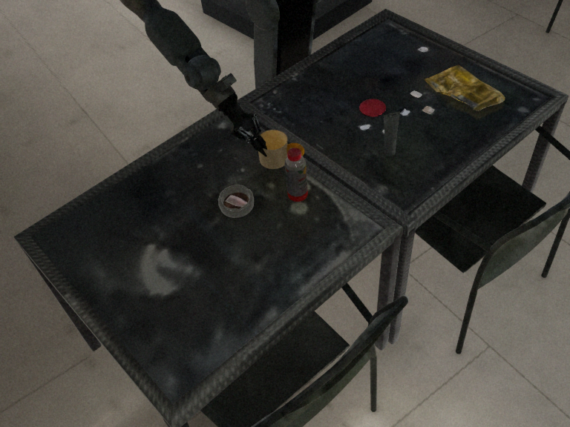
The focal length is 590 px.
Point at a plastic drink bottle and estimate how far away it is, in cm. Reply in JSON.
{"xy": [301, 193], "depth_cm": 172.3}
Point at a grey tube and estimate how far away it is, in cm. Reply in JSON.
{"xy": [390, 143], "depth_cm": 181.4}
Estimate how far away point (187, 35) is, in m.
1.689
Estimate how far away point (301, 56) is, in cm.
229.8
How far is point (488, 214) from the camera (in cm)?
202.1
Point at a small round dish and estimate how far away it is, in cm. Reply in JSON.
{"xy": [231, 208], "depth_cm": 170.9}
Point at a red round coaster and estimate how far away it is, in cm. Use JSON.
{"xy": [378, 110], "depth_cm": 199.7}
